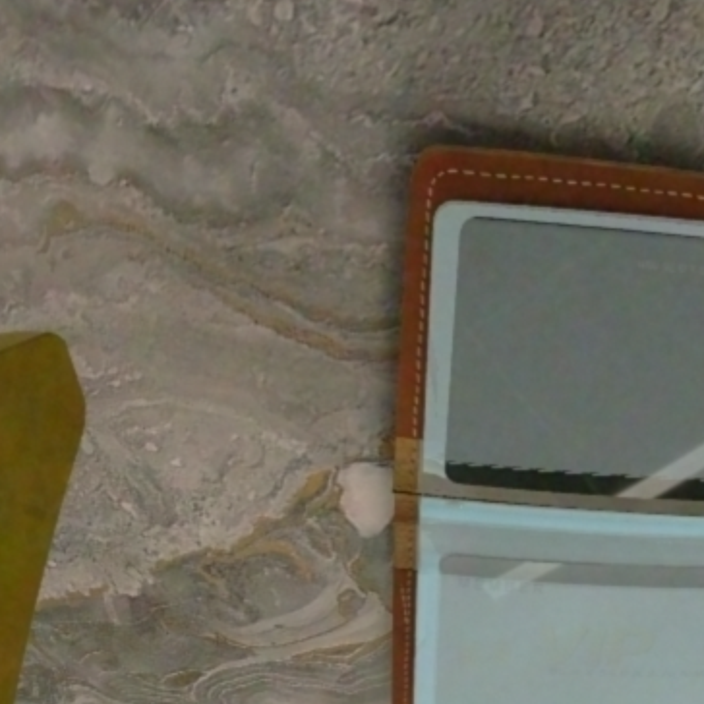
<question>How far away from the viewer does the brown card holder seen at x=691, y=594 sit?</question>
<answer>I'd estimate 146 mm.</answer>
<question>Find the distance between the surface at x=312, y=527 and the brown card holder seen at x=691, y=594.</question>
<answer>Around 85 mm, point to point.</answer>
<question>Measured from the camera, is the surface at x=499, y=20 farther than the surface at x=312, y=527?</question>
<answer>No</answer>
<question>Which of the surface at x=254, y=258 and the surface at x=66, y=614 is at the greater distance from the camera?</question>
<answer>The surface at x=66, y=614 sits farther back.</answer>
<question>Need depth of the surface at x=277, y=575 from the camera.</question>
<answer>Depth: 181 mm.</answer>
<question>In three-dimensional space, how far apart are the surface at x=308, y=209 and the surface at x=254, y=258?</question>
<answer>Roughly 15 mm.</answer>
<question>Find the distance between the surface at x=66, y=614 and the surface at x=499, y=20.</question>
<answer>About 193 mm, straight-line.</answer>
